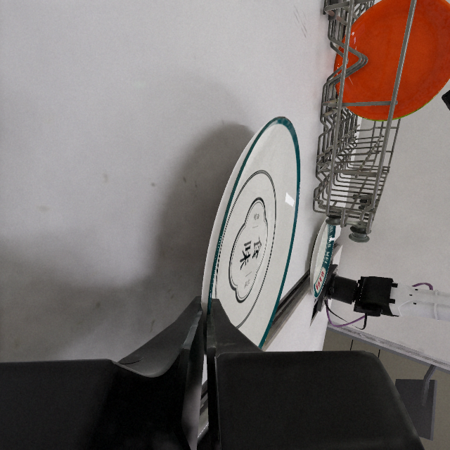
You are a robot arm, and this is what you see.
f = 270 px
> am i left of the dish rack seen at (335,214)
yes
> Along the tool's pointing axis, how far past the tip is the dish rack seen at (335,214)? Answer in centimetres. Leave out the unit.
25.5
